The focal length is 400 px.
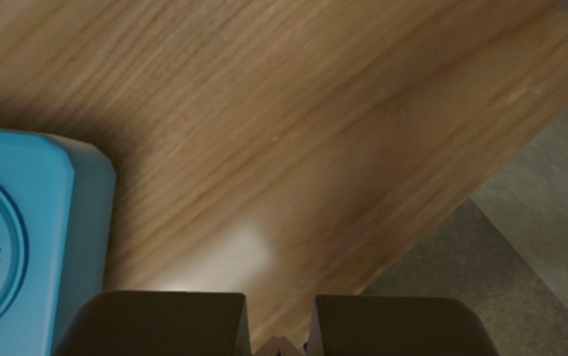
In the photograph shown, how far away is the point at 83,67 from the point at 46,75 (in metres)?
0.02

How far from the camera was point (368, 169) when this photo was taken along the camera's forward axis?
0.657ft

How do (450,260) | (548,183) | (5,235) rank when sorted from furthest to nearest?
(450,260)
(548,183)
(5,235)

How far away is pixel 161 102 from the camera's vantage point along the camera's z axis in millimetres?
198

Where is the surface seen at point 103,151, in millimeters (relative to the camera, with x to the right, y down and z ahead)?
(-88, -13, 197)

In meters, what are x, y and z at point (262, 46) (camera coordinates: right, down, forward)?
(-0.011, -0.065, 0.201)

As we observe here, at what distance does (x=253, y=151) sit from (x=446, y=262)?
1016mm

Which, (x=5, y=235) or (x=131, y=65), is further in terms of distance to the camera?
(x=131, y=65)

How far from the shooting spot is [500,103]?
20.3 cm

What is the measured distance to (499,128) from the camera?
203mm

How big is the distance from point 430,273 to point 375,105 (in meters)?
0.98

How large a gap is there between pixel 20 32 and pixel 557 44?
0.27 m

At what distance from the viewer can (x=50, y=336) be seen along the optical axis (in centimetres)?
15.1

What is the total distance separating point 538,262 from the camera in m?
1.02

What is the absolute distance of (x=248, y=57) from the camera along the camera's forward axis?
7.88 inches

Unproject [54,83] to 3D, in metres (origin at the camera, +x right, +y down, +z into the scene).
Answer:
(-0.112, -0.046, 0.197)

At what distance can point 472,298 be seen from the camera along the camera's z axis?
107.7cm

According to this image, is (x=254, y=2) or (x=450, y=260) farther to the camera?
(x=450, y=260)

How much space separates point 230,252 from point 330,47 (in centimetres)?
11.3

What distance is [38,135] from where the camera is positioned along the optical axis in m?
0.15

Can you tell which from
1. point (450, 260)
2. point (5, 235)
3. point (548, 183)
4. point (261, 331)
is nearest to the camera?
point (5, 235)

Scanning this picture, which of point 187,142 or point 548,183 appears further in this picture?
point 548,183

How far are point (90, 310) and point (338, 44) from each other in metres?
0.18
